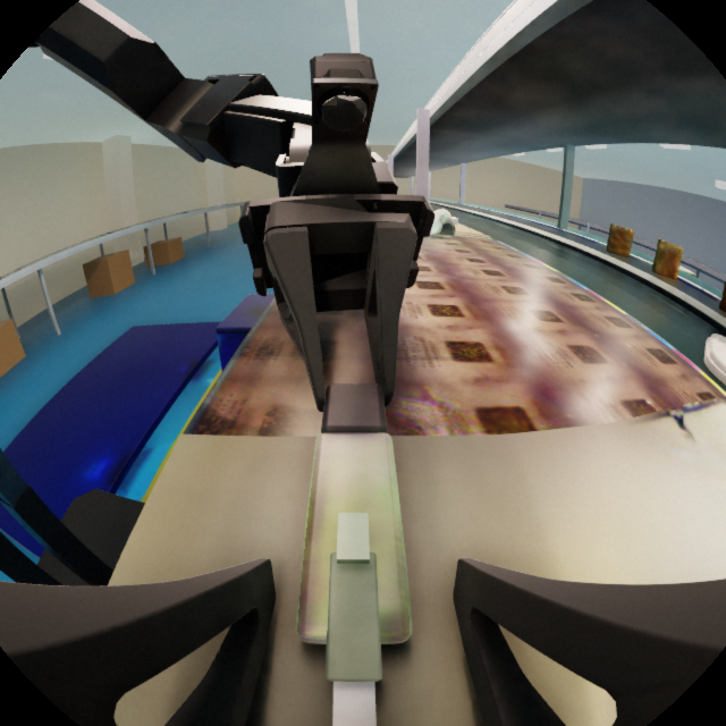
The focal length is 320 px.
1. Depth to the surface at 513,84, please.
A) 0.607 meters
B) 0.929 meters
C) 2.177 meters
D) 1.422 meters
A)
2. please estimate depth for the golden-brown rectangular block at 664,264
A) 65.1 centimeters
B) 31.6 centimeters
A)
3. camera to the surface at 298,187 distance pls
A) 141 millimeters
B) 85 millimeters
A)
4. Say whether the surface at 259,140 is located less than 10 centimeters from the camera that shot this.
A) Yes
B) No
B)
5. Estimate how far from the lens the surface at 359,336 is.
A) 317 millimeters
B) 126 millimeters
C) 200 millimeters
C)
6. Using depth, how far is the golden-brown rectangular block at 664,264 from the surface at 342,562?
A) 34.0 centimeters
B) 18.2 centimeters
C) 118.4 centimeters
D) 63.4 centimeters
C)
